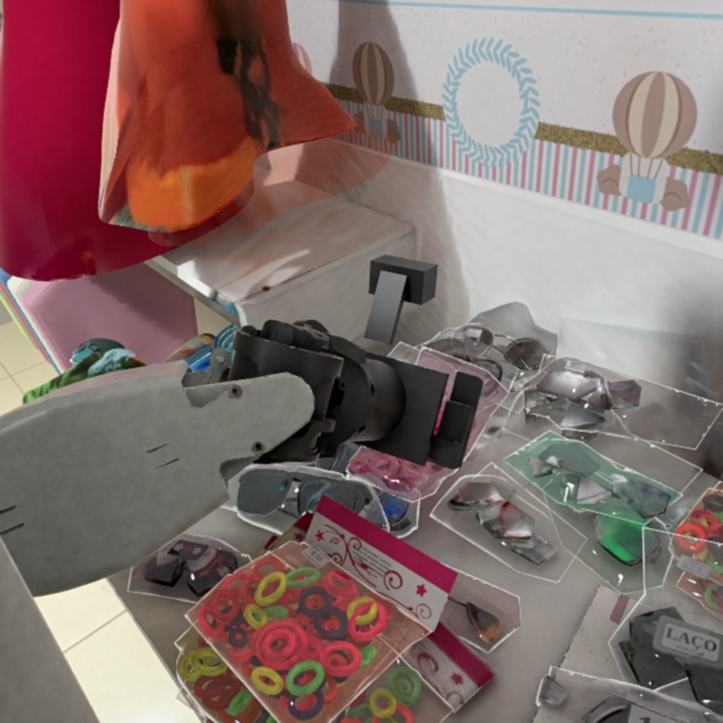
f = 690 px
front-most of the bagged round sunglasses @ <507, 325>, the bagged silvery bow @ <601, 397>: the bagged silvery bow
the green plastic packet @ <564, 461> or the multicolour hair tie pack @ <333, 619> farther away: the green plastic packet
the green plastic packet @ <564, 461> to the multicolour hair tie pack @ <333, 619> straight line: 0.24 metres
camera-nearest of the clear plastic packet @ <536, 542> and pixel <497, 450>: the clear plastic packet @ <536, 542>
farther from lens, pixel <89, 689> or pixel <17, 27>: pixel <89, 689>
pixel <202, 313> camera range: 1.47 metres
pixel <679, 451> camera depth: 0.65 metres
pixel <289, 102> z-depth: 0.61 metres
